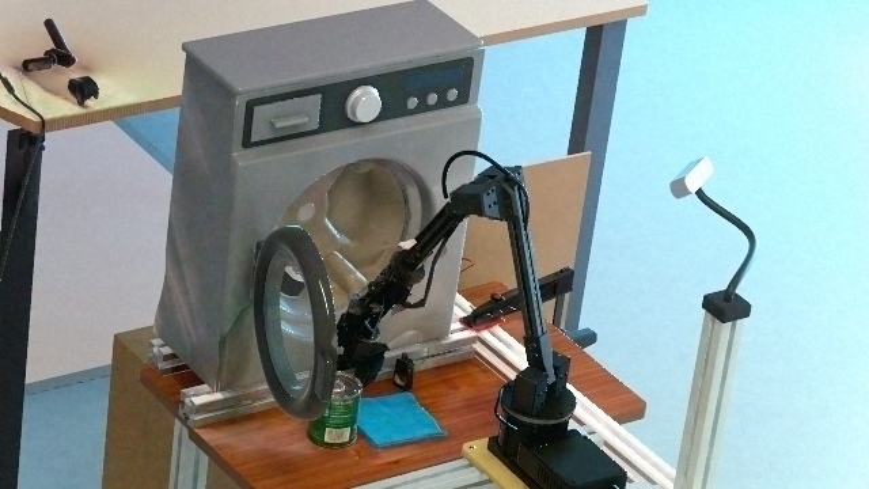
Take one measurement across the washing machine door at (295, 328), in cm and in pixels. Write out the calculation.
Real span ~ 24.5 cm
Opposite edges: (276, 229), (314, 419)
Span in the image = sqrt((314 - 276)**2 + (419 - 229)**2) = 194 px
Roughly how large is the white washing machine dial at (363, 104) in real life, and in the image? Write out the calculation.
Real span ~ 5.0 cm
Opposite edges: (350, 118), (377, 91)
Span in the image = sqrt((377 - 350)**2 + (118 - 91)**2) = 38 px
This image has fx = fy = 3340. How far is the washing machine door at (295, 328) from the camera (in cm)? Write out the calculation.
Depth = focal length * real span / span in the image = 3340 * 24.5 / 194 = 421.8 cm
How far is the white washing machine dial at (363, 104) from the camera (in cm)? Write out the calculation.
Depth = focal length * real span / span in the image = 3340 * 5.0 / 38 = 439.5 cm
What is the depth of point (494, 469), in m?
4.30
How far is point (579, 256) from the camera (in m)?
6.02
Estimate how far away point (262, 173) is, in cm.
426.7
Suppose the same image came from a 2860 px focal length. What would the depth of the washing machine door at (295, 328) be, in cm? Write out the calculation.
Depth = focal length * real span / span in the image = 2860 * 24.5 / 194 = 361.2 cm
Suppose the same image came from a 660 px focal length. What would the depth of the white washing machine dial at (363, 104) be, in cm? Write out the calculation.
Depth = focal length * real span / span in the image = 660 * 5.0 / 38 = 86.8 cm
